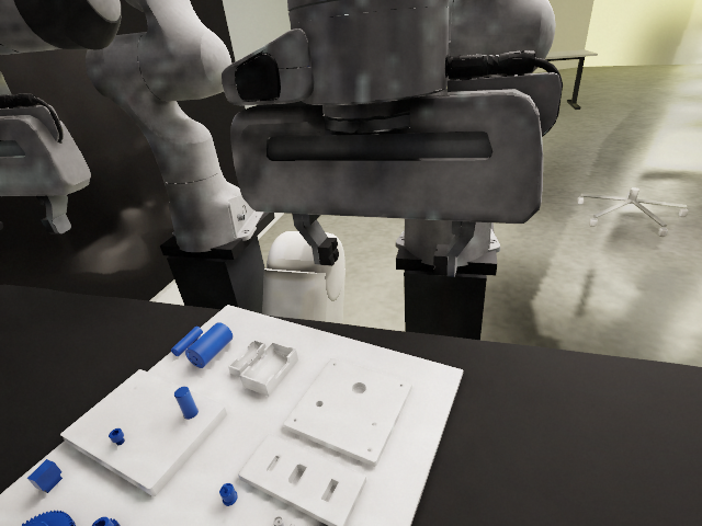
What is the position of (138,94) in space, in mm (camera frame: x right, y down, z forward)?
(-362, -287, 673)

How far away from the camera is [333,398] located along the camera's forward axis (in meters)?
0.455

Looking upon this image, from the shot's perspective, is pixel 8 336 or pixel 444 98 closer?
pixel 444 98

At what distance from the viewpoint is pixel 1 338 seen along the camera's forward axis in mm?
637

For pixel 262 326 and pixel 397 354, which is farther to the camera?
pixel 262 326

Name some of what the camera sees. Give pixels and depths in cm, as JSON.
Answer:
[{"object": "large blue cylinder", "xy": [219, 341], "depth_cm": 53.7}, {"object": "blue short cylinder", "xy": [189, 402], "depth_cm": 43.3}, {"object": "slim blue cylinder", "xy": [196, 330], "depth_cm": 57.7}]

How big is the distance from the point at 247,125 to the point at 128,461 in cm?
36.5

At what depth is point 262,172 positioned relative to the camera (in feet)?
0.894

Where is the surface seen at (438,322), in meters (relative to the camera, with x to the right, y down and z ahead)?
(0.163, 0.112, 0.738)

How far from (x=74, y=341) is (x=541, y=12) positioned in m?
0.800

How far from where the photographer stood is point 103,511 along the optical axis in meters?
0.375

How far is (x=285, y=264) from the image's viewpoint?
2.566 ft

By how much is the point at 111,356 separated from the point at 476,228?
1.959ft

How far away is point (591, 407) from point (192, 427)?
438 mm

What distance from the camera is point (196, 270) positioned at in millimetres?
826

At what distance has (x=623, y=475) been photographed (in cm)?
36.7

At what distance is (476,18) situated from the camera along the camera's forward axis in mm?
497

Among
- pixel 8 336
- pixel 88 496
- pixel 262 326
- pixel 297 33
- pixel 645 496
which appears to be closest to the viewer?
pixel 297 33
